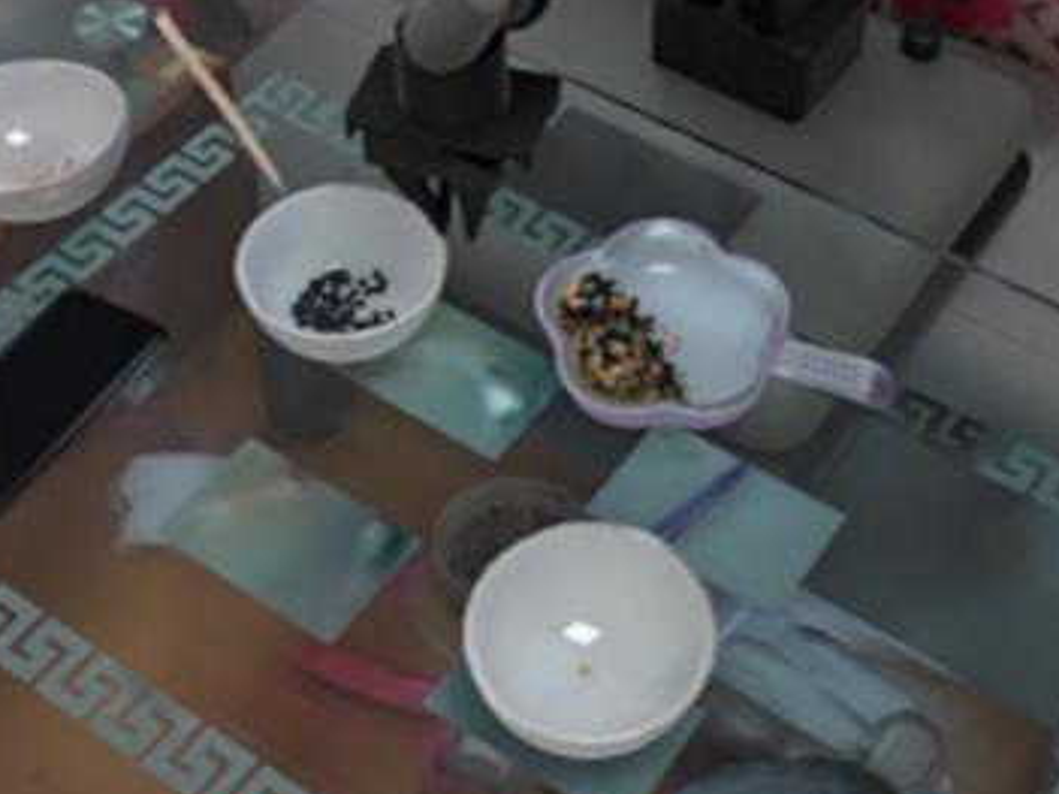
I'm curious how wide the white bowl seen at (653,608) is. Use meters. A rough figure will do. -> 0.12 m
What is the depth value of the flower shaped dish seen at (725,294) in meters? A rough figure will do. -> 1.06 m
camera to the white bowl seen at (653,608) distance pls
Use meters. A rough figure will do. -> 0.89 m
